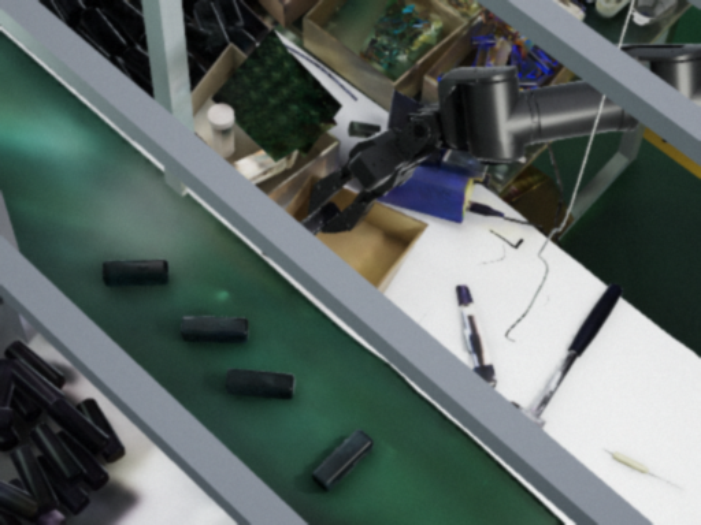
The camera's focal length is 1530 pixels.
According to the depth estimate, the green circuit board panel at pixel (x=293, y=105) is 2.34 metres from the camera.
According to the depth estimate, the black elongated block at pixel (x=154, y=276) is 2.25 metres from the camera.
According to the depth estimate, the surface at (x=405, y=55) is 2.42 metres from the camera.
